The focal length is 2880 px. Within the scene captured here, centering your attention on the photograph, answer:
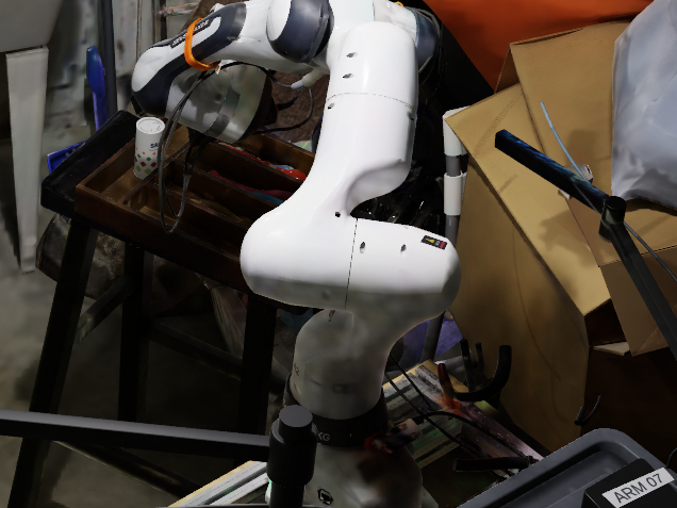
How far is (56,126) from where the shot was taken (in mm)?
5512

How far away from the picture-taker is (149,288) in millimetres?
4633

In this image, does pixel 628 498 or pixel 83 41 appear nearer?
pixel 628 498

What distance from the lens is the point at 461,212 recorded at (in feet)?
14.46

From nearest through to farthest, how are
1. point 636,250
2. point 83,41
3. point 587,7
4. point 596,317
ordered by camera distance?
1. point 636,250
2. point 596,317
3. point 587,7
4. point 83,41

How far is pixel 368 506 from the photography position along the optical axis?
345.8 cm

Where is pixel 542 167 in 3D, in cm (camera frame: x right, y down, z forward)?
(26.9, -11.4, 379.4)

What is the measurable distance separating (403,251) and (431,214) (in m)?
1.46

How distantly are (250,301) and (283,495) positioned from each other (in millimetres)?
1203

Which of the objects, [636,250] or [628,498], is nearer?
[628,498]

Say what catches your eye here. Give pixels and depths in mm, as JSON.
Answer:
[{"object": "storage box", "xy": [550, 496], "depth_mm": 3453}]

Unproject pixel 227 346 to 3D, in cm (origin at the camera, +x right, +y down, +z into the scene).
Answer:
(-19.6, 16.3, 506.9)

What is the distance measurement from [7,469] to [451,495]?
1.33 meters

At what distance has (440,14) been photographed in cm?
426.4

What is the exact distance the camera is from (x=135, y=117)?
174.21 inches

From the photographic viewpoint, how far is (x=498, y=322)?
4.33 m

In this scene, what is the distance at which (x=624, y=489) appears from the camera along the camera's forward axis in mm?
3397

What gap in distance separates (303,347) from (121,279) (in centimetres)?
119.8
